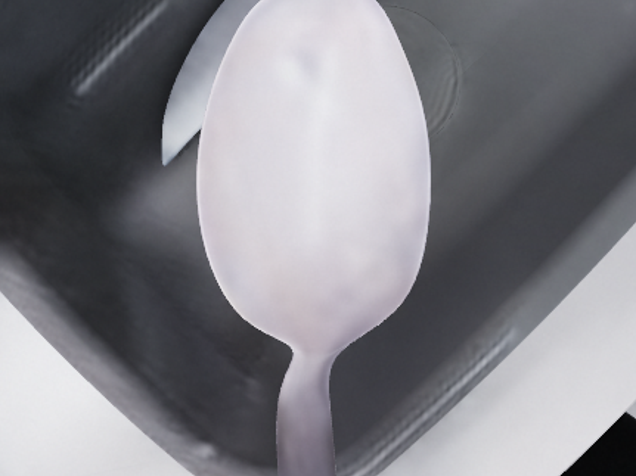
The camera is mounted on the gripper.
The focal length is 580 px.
1. How far is the white spoon near (304, 111) from where the picture was taken? Round it.
4 inches
2. Is the spot at pixel (15, 464) further back in the scene than the spot at pixel (365, 266)? Return a boolean.
true
3. Tell me how far into the scene the spot at pixel (356, 67) sits, measured from the camera. Round it.
3 inches
4. Give me the depth of the spot at pixel (117, 431). Round it.
6 inches
5. How far are the spot at pixel (15, 464) and the white spoon near (304, 111) from each other? Round it.
5 inches
